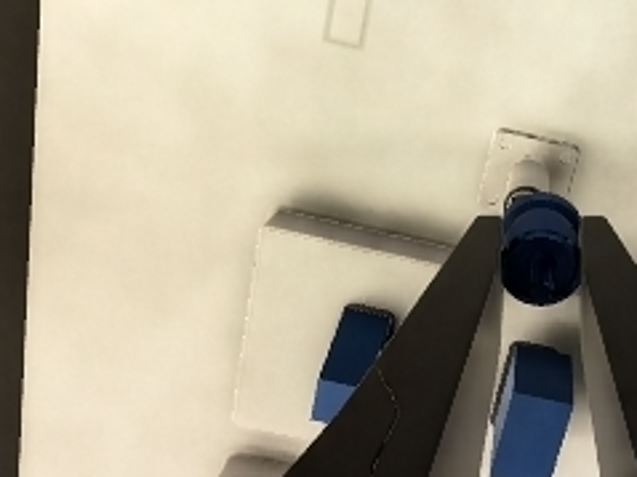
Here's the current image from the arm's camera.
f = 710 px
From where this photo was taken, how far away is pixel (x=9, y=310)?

200 millimetres

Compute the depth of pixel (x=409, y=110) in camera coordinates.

143 millimetres

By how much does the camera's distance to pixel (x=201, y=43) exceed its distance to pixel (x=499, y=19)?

21 millimetres

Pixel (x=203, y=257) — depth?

171 millimetres

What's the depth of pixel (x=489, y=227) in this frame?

107 millimetres

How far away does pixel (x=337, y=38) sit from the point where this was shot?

141 millimetres

